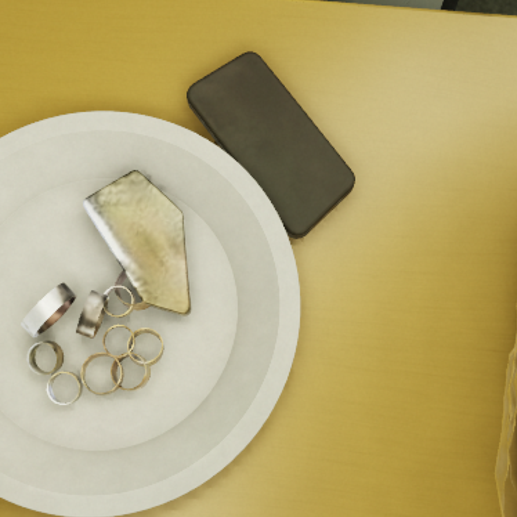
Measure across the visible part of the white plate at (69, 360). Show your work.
True span: about 23.0 cm
Opposite edges: (0, 138), (201, 484)
Span in pixels = sqrt((201 - 0)^2 + (484 - 138)^2) = 400 px
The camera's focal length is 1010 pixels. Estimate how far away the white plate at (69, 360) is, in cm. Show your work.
Depth = focal length * true span / span in pixels = 1010 * 23.0 / 400 = 58.1 cm
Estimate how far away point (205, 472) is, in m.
0.548
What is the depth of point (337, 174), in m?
0.591
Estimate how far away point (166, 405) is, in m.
0.576
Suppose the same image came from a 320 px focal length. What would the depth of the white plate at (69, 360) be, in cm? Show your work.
Depth = focal length * true span / span in pixels = 320 * 23.0 / 400 = 18.4 cm
